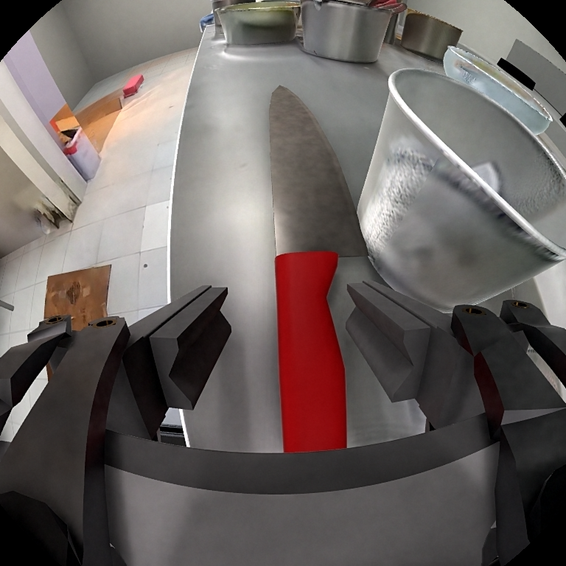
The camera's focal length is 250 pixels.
* **the point at column 173, row 188 L-R distance from jaws:** 8.5 centimeters to the left
* **in-hand camera vertical offset from the tool axis to the metal container located at column 341, row 35:** 34.9 centimeters up
* **in-plane offset from the gripper's centerline to the point at column 273, row 67:** 1.5 centimeters to the left, then 27.8 centimeters up
* **Wrist image vertical direction from the gripper axis for the point at column 173, row 188:** up
* **gripper line to the point at column 434, row 129, vertical (wrist cam):** 11.1 centimeters up
* **remaining stroke from the gripper tips to the metal container located at column 341, row 35:** 18.8 centimeters
* **forward TCP travel left to the point at column 173, row 188:** 7.0 centimeters
